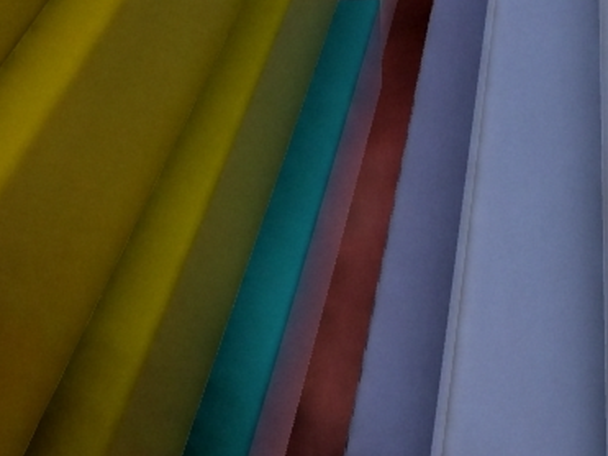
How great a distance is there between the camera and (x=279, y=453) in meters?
0.089

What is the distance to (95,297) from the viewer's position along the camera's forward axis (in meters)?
0.062

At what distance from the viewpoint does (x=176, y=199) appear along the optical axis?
0.071m

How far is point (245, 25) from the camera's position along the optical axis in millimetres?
91

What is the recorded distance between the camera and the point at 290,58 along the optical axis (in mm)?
98

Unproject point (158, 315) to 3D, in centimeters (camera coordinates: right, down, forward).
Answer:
(-1.8, 1.1, 6.1)

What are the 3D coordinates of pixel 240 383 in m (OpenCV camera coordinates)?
(-0.010, 0.024, 0.077)

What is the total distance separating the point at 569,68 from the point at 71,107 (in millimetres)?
55

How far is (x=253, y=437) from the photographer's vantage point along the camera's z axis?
7.3 cm

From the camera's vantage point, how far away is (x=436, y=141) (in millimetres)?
91

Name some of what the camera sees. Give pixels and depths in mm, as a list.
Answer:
- yellow slab (84, 77): 56 mm
- pale lavender slab (518, 360): 45 mm

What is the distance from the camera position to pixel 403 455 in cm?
6.3

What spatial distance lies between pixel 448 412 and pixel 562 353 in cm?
1.1

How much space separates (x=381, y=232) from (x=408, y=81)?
57mm
